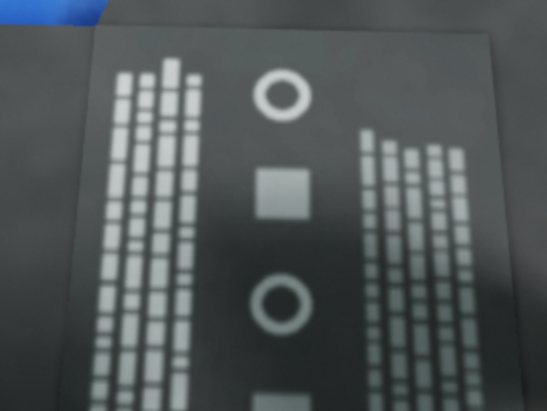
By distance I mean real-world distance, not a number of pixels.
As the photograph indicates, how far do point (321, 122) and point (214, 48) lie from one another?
0.55 inches

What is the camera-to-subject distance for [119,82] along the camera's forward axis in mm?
94

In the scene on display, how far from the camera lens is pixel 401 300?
87 millimetres

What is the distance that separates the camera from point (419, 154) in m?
0.093

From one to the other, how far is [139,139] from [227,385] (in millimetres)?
26

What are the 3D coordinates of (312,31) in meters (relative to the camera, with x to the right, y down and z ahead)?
(0.004, -0.019, 0.097)

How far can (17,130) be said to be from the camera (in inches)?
3.63

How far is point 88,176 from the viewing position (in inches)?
3.56

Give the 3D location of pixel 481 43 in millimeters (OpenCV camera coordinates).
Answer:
(22, -17, 98)

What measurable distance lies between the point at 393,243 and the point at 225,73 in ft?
0.081

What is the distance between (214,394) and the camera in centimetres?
8.4

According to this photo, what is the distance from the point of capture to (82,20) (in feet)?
0.357

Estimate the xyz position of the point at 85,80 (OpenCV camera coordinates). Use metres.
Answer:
(-0.020, -0.013, 0.094)

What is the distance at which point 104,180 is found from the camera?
90 mm

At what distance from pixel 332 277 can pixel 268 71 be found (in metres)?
0.023

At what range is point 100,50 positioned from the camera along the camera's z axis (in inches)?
3.76
